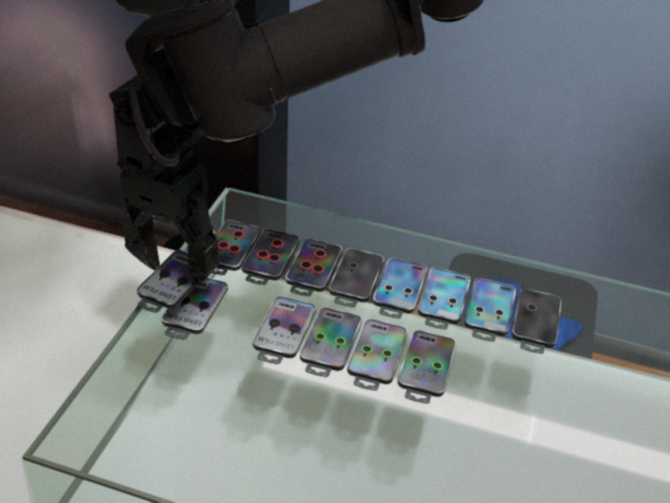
### How wide is the blue shiny packet located at [438, 302] where the fingers would close on it (mm)?
roughly 56 mm

### I want to know how far the blue shiny packet located at [438, 302] is from the camera. Answer in mm.
roughly 1021 mm

